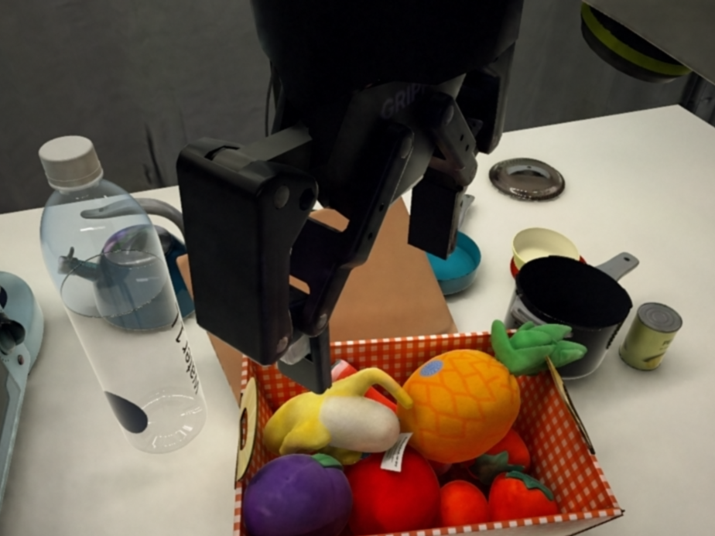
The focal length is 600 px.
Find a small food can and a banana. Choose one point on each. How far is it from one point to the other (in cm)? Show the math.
Small food can: at (653, 329), depth ≈ 59.4 cm
Banana: at (311, 427), depth ≈ 45.2 cm
Gap in the image plane ≈ 33.2 cm
Depth gap = 59.4 - 45.2 = 14.2 cm
Distance = √(gap in the image plane² + depth gap²) = √(33.2² + 14.2²) = 36.1 cm
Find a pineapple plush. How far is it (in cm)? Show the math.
Location: (446, 411)
Edge pixels: (442, 354), (505, 435)
Apparent size = √((505 - 442)² + (435 - 354)²) = 103 px
Real size ≈ 8.1 cm
Depth = focal length · real size / apparent size = 600 · 8.1 / 103 = 47.2 cm
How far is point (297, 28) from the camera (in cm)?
13.9
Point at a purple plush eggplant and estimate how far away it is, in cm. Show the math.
Location: (278, 489)
Edge pixels: (243, 503), (352, 492)
Apparent size = √((352 - 243)² + (503 - 492)²) = 110 px
Real size ≈ 7.9 cm
Depth = focal length · real size / apparent size = 600 · 7.9 / 110 = 43.1 cm
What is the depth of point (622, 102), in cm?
184.5
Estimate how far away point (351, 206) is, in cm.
18.0
